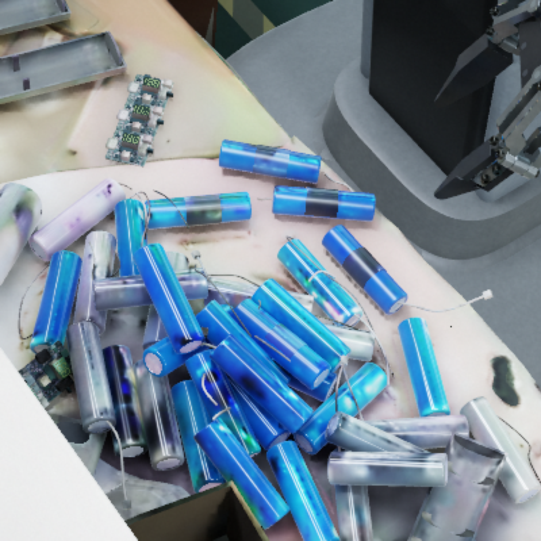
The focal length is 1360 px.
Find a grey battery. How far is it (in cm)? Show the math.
Position in the image: (81, 338)
Edges: (81, 420), (114, 413)
Apparent size = √((114 − 81)² + (420 − 413)²) = 34 px
True size ≈ 1.8 cm
Depth = focal length × true size / apparent size = 1360 × 1.8 / 34 = 72.0 cm
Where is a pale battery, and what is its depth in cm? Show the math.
Position in the image: (413, 467)
Edges: (327, 467), (447, 470)
Apparent size = √((447 − 327)² + (470 − 467)²) = 120 px
True size ≈ 6.5 cm
Depth = focal length × true size / apparent size = 1360 × 6.5 / 120 = 73.7 cm
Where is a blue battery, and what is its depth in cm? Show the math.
Position in the image: (253, 382)
Edges: (219, 344), (304, 423)
Apparent size = √((304 − 219)² + (423 − 344)²) = 116 px
True size ≈ 6.4 cm
Depth = focal length × true size / apparent size = 1360 × 6.4 / 116 = 75.0 cm
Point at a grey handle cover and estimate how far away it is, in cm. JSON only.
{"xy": [88, 57], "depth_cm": 90.5}
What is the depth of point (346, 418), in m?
0.746
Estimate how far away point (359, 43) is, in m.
1.530
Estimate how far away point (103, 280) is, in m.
0.773
